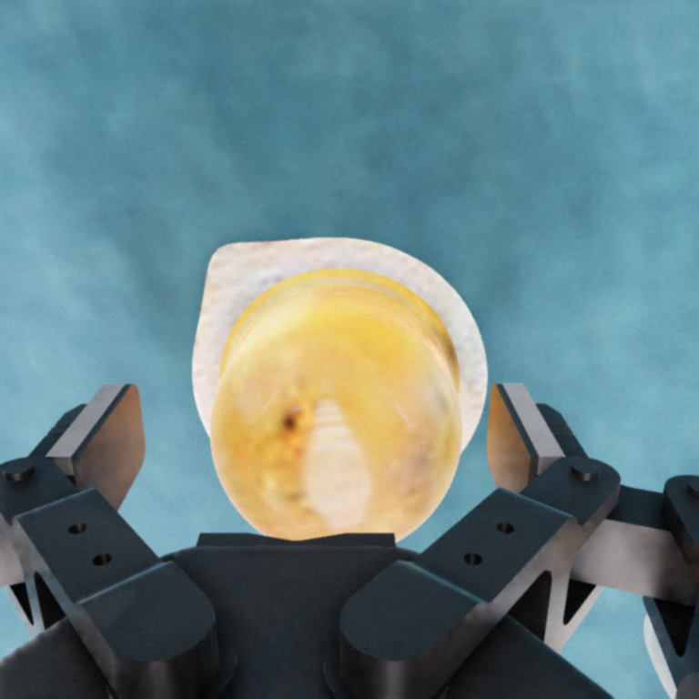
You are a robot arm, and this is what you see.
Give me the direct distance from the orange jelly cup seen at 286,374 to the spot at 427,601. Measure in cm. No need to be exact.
8 cm
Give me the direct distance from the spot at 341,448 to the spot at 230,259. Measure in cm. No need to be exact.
7 cm
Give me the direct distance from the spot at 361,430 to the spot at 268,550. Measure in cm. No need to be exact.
5 cm
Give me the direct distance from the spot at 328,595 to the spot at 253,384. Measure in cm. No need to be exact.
7 cm
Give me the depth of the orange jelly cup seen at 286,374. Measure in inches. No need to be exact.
6 in
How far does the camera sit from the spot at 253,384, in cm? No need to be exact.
15 cm
